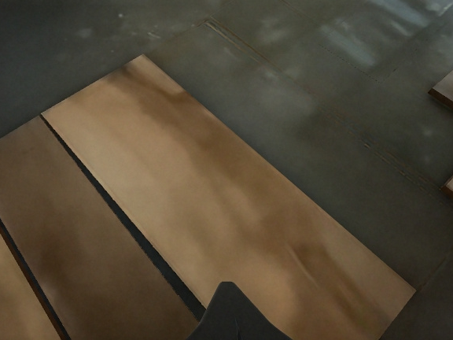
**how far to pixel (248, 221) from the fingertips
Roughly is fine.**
Looks like 0.07 meters.

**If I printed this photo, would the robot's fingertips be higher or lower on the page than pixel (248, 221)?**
The robot's fingertips are lower in the photo.

